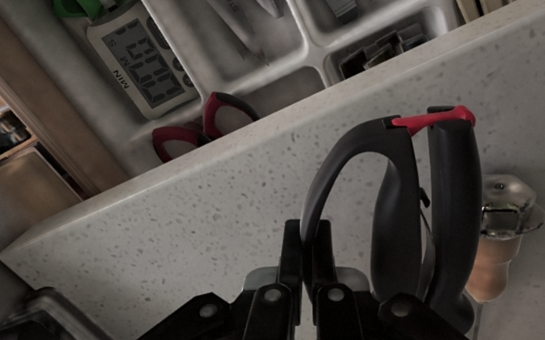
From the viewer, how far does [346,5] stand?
0.977 ft

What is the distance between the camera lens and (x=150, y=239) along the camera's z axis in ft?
0.803

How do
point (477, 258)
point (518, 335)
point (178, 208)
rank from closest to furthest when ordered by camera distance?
1. point (477, 258)
2. point (178, 208)
3. point (518, 335)

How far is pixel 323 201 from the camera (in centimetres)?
13.1

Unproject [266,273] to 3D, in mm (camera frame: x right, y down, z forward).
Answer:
(-2, 36, 131)

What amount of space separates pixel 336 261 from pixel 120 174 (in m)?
0.205

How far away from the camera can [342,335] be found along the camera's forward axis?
0.327 feet

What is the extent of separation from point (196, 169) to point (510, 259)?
176mm

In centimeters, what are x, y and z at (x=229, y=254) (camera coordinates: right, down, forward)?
(-2.7, 5.4, 24.4)

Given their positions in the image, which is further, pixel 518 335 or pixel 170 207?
pixel 518 335

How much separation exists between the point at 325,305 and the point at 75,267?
8.26 inches

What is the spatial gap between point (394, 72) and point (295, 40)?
0.153 m

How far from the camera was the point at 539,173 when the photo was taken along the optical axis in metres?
0.196

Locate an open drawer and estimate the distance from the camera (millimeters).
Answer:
(3, 71), 284 millimeters

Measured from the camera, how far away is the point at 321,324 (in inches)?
4.09

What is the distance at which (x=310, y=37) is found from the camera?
0.927 feet

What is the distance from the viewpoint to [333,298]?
11.1 cm

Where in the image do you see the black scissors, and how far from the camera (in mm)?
(456, 129), 112 mm

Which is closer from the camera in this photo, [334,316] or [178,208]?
[334,316]
